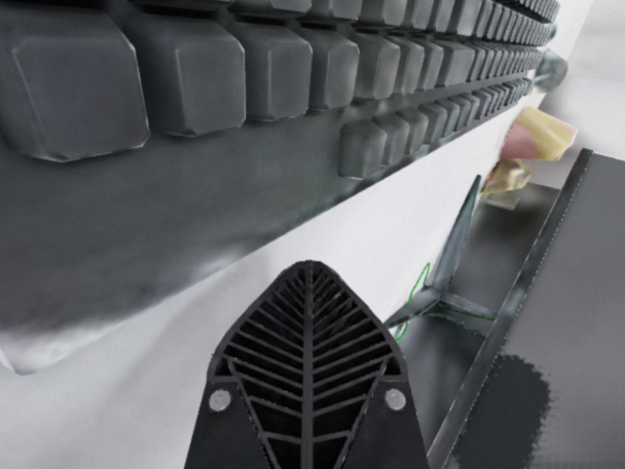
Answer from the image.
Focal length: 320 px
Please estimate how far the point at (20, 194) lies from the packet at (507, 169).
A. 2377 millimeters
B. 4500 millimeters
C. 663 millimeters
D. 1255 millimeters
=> C.
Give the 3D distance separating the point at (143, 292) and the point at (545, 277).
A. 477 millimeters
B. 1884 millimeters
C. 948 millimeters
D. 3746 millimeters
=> A.
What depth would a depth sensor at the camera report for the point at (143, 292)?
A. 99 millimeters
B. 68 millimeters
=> B.
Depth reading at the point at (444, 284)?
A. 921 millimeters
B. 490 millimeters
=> B.
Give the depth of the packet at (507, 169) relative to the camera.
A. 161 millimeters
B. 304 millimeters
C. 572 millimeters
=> C.
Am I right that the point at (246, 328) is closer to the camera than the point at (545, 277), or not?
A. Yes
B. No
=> A.
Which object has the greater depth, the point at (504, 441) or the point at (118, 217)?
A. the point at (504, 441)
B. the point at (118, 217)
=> A.
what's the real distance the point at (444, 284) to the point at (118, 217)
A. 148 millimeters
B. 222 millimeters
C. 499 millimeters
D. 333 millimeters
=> C.
